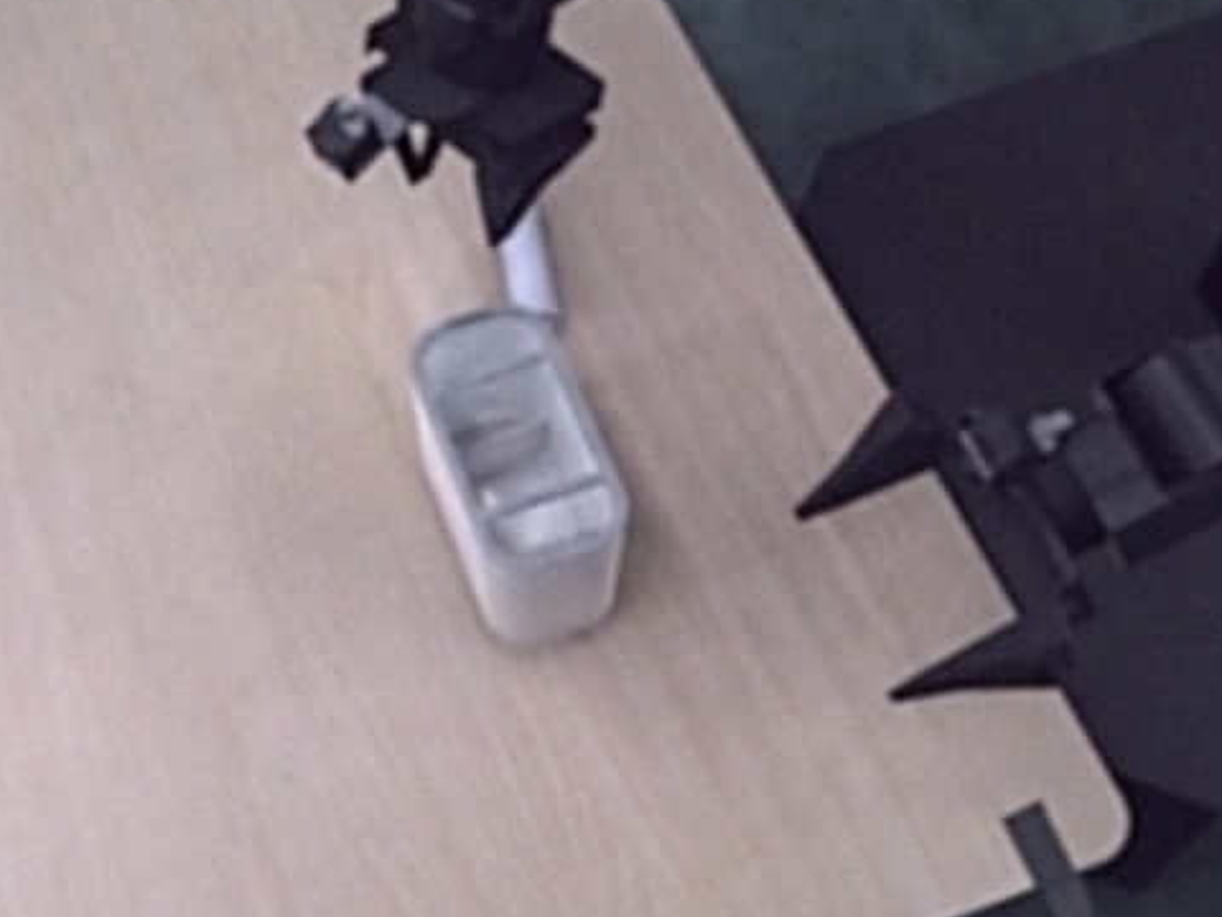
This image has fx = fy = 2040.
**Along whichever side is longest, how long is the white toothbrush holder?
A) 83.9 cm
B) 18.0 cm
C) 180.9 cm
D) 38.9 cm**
B)

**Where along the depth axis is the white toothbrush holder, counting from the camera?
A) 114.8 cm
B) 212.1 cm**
A)

